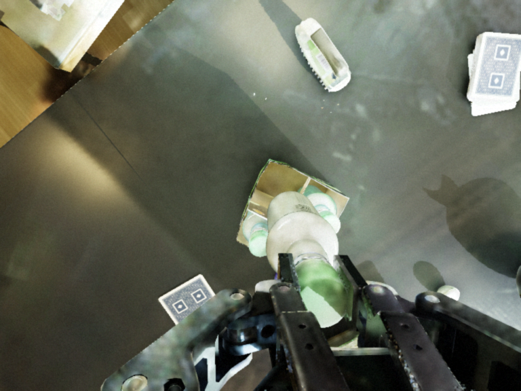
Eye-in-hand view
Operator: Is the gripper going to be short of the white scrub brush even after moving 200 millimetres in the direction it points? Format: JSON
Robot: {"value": true}
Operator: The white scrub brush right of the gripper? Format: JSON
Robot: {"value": true}
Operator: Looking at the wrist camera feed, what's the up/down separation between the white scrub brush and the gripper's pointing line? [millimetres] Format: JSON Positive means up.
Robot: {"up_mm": 172}
